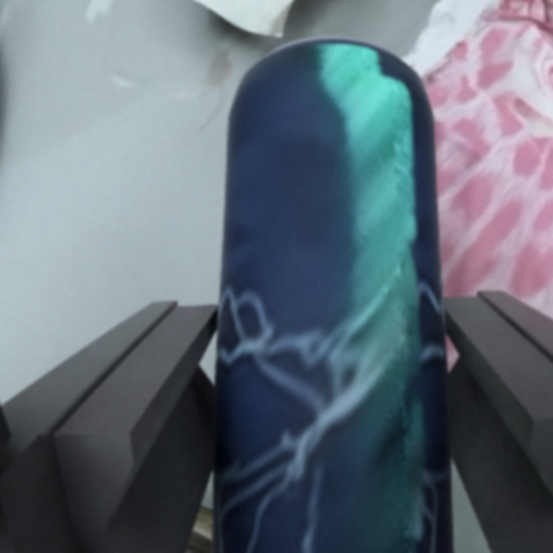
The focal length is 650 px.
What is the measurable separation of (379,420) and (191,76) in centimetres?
16.6

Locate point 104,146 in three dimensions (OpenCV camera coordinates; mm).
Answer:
(-57, -44, 211)

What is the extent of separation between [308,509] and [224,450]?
17mm

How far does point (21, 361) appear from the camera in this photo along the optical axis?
193mm

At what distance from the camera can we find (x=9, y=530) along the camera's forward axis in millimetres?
46

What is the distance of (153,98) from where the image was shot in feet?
0.707

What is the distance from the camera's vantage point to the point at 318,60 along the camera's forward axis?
0.095m

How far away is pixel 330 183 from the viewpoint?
0.296 feet

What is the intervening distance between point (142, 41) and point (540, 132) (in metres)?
0.141

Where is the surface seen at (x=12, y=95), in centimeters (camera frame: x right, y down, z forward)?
(-9.3, -6.7, 21.6)

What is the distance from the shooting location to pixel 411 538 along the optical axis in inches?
3.18

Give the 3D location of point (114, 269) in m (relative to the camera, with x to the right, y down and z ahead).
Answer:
(-0.050, -0.003, 0.201)

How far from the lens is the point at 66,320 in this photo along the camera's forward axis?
0.645 ft

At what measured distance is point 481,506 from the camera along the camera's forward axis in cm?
7.3

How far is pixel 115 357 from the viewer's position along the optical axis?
3.08 inches
